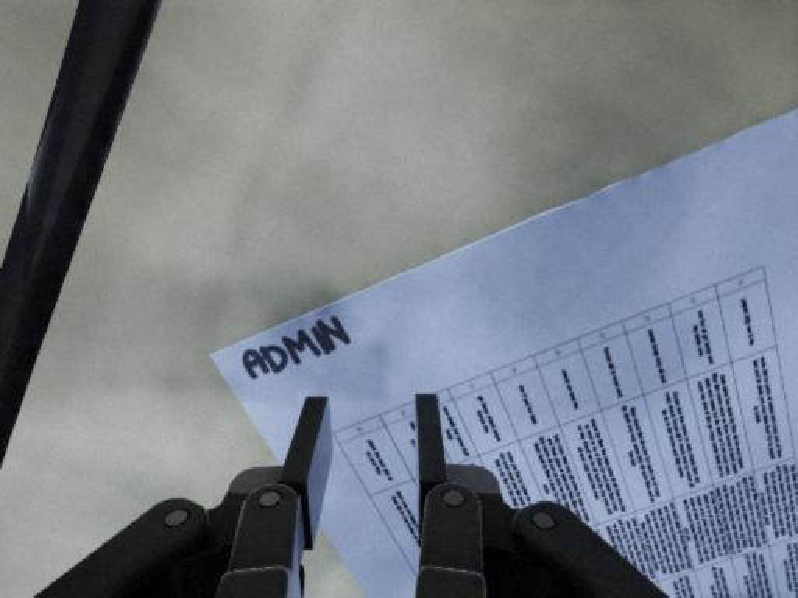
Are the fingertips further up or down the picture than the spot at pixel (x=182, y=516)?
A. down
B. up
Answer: B
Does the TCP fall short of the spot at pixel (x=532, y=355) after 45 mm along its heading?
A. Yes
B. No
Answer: B
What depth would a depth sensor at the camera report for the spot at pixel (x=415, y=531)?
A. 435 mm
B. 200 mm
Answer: B
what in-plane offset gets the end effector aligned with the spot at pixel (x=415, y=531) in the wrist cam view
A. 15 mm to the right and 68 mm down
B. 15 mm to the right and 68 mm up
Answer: A
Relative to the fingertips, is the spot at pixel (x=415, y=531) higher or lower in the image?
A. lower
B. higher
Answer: A
